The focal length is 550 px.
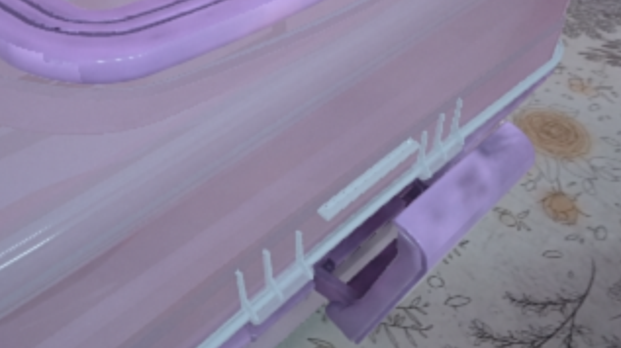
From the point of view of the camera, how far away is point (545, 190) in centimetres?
28.6

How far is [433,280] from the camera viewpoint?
0.771ft

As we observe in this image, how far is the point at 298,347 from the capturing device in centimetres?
20.1

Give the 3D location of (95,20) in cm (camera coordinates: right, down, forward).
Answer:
(-4.1, -2.8, 10.1)

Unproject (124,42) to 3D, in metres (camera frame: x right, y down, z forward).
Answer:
(-0.034, -0.023, 0.096)

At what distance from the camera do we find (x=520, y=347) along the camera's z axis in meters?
0.221

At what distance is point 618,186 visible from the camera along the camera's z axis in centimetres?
29.8

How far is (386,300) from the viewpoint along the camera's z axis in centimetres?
12.3

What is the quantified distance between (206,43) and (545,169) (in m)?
0.236

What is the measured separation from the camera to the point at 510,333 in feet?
0.737

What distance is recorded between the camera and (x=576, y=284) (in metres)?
0.249

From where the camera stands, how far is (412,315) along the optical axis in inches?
8.69

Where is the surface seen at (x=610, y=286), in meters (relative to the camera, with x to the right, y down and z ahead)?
(0.123, 0.050, 0.252)
